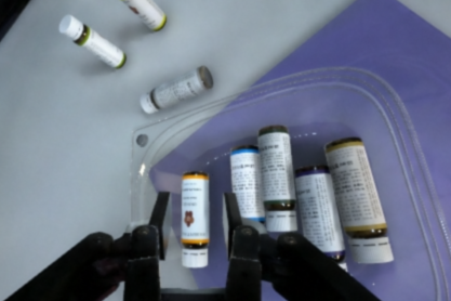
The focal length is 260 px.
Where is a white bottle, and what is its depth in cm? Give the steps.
Position in the image: (354, 214)
Endpoints: (343, 138), (367, 238)
Size in the image = √((367 - 343)² + (238 - 138)²) = 103 px
Real size ≈ 6.3 cm
Distance from the camera = focal length · real size / size in the image = 260 · 6.3 / 103 = 15.9 cm
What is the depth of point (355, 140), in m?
0.170
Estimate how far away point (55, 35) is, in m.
0.434
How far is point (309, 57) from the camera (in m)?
0.217
